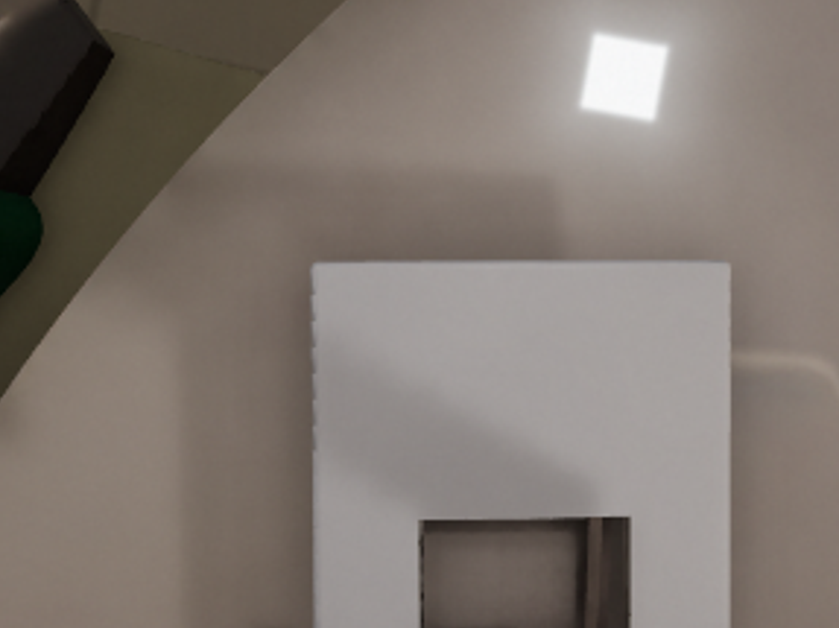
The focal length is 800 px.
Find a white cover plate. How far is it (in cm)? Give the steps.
Pixel: (618, 389)
Opposite edges: (313, 517), (730, 517)
Size in the image = 730 - 313 = 417 px
Actual size ≈ 7.9 cm
Distance = focal length · actual size / size in the image = 800 · 7.9 / 417 = 15.2 cm
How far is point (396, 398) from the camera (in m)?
0.149
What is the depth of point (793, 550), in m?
0.182
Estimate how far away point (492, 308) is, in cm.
14.9
